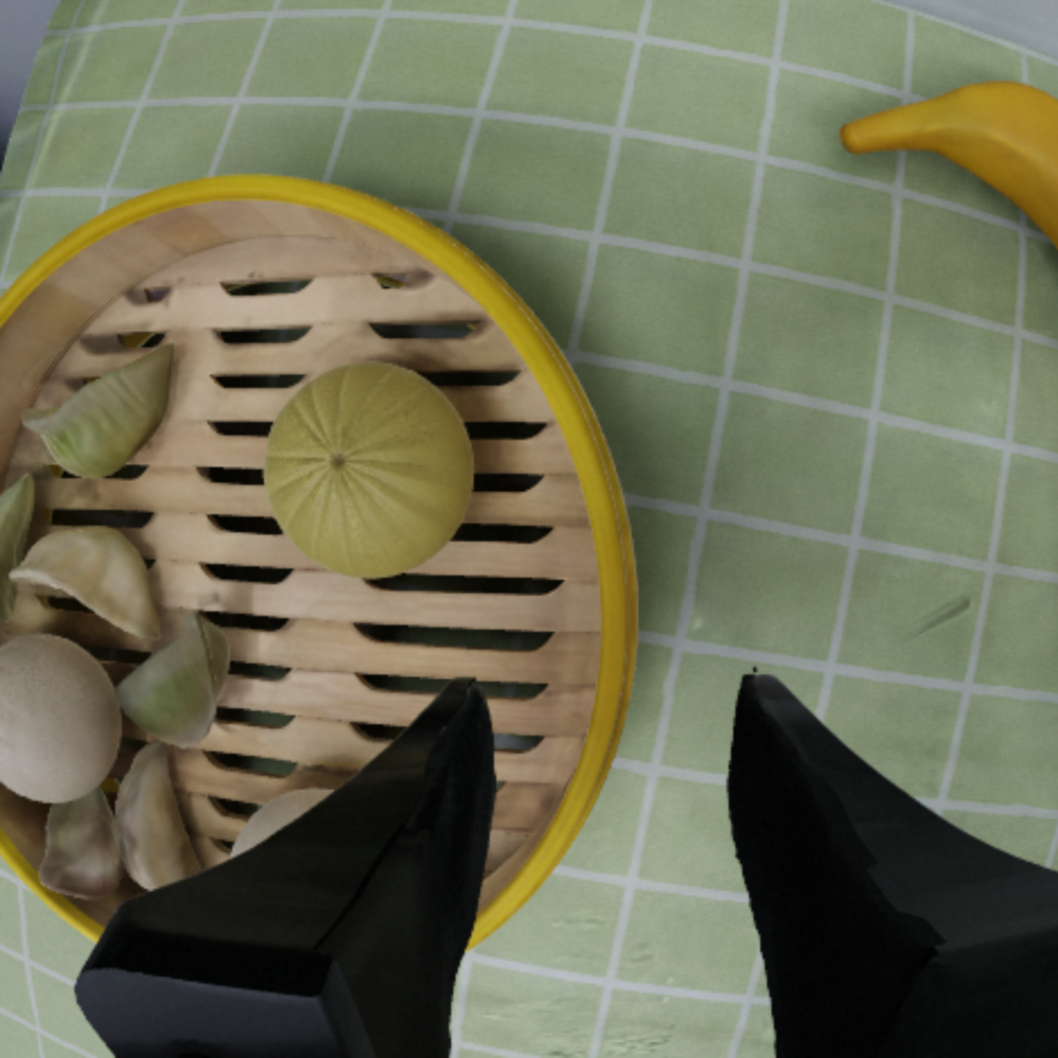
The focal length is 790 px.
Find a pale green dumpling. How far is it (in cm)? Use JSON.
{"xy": [140, 398], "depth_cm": 19.2}
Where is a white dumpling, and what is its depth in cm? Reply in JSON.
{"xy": [150, 808], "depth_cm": 18.6}
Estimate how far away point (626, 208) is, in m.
0.24
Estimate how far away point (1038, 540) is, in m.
0.23
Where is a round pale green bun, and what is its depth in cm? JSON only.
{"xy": [404, 481], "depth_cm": 16.8}
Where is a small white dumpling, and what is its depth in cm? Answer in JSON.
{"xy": [86, 574], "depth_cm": 18.3}
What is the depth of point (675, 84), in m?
0.24
